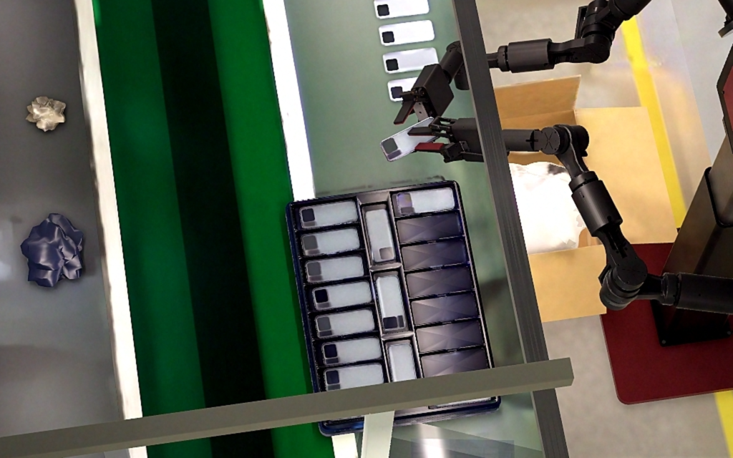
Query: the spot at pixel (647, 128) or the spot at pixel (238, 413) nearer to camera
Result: The spot at pixel (238, 413)
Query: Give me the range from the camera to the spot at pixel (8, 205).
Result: 15.7 ft
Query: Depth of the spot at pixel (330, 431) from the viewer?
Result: 14.9 ft
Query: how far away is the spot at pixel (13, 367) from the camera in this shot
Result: 15.2 ft
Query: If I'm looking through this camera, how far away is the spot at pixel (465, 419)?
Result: 15.1 ft
